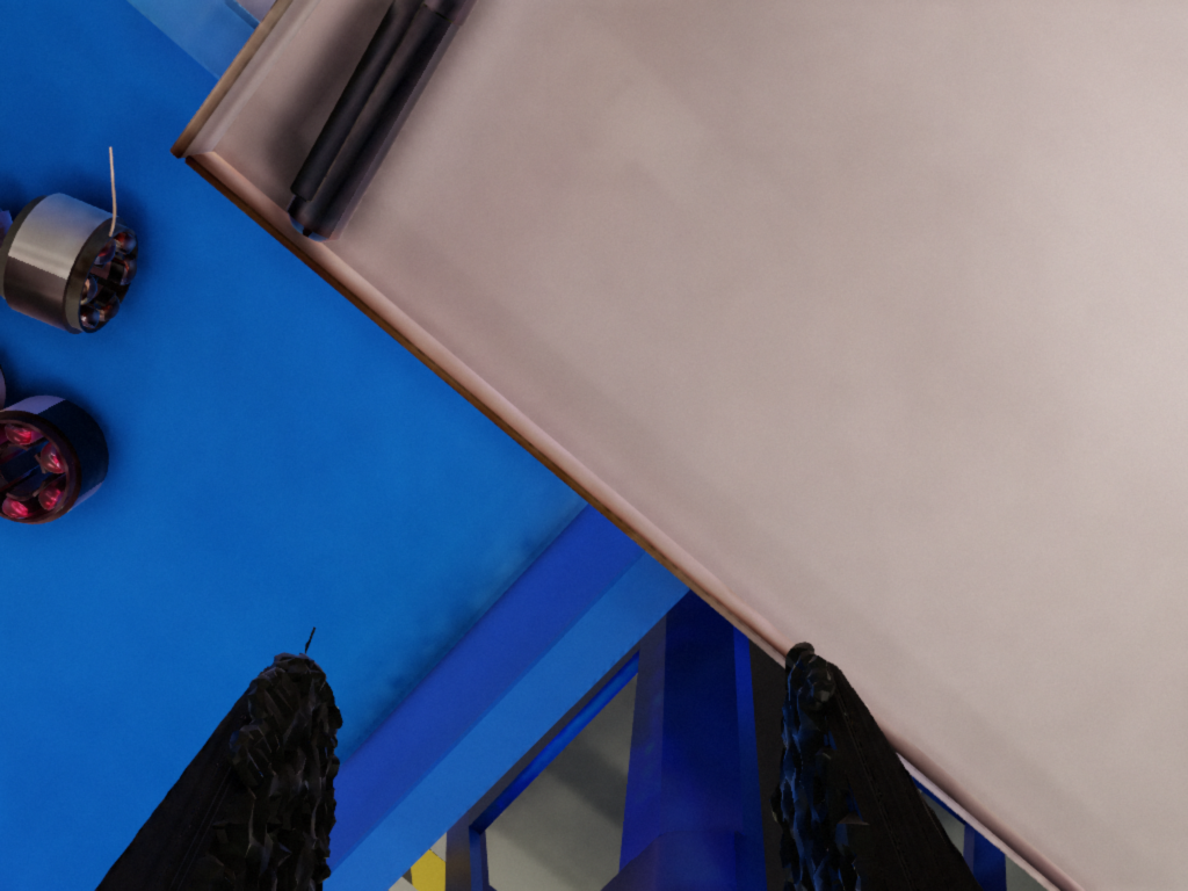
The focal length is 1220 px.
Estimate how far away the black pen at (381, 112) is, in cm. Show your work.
Real size ~ 1.3 cm
Edges: (343, 90), (403, 125)
Size in pixels = sqrt((403 - 343)**2 + (125 - 90)**2) = 69 px
Distance from the camera = focal length * real size / size in pixels = 1220 * 1.3 / 69 = 23.0 cm
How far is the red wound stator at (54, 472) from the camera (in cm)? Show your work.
Real size ~ 3.7 cm
Edges: (54, 396), (54, 519)
Size in pixels = 519 - 396 = 123 px
Distance from the camera = focal length * real size / size in pixels = 1220 * 3.7 / 123 = 36.7 cm
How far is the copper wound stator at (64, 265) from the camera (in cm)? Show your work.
Real size ~ 3.9 cm
Edges: (8, 304), (126, 223)
Size in pixels = sqrt((126 - 8)**2 + (304 - 223)**2) = 143 px
Distance from the camera = focal length * real size / size in pixels = 1220 * 3.9 / 143 = 33.3 cm
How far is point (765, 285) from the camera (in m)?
0.228
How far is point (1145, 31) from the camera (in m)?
0.209
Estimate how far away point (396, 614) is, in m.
0.389
